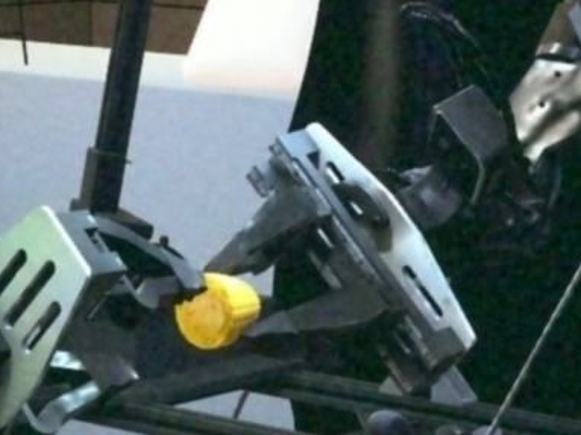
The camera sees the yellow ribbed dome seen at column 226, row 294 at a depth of 1.35 m.
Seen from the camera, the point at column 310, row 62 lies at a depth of 2.21 m.
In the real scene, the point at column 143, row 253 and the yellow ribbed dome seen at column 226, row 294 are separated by 0.10 m, point to point.
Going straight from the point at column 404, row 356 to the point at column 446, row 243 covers 0.08 m.
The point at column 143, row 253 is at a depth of 1.26 m.
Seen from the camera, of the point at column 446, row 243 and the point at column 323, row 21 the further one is the point at column 323, row 21.
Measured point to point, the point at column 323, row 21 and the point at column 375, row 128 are 0.12 m apart.
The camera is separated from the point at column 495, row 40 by 1.97 m.
